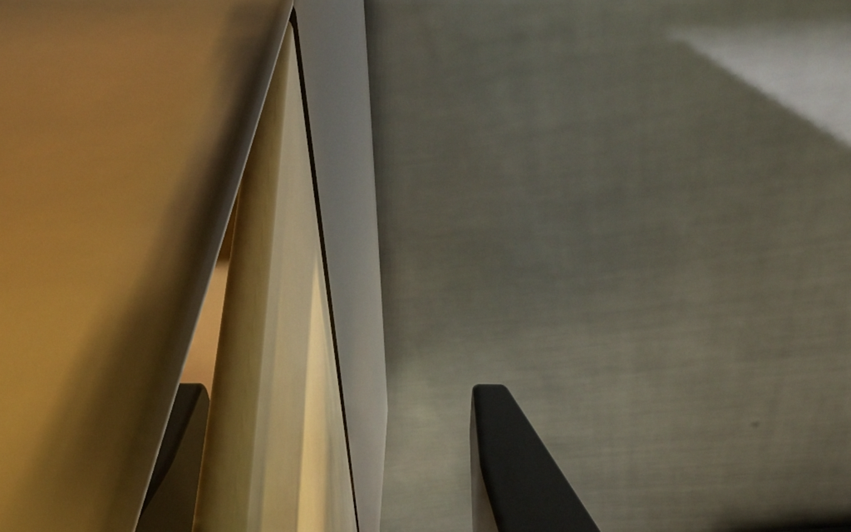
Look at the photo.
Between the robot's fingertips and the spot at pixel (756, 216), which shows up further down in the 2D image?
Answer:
the robot's fingertips
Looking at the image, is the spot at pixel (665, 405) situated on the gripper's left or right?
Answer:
right
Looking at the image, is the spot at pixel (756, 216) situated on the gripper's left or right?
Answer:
right
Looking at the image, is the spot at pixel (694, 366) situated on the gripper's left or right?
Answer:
right
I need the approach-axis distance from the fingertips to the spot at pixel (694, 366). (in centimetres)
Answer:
4.7 centimetres
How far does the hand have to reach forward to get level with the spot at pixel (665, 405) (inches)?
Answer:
1.9 inches
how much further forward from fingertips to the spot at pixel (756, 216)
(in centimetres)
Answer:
4.6 centimetres
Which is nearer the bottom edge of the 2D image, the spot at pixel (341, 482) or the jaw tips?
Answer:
the spot at pixel (341, 482)
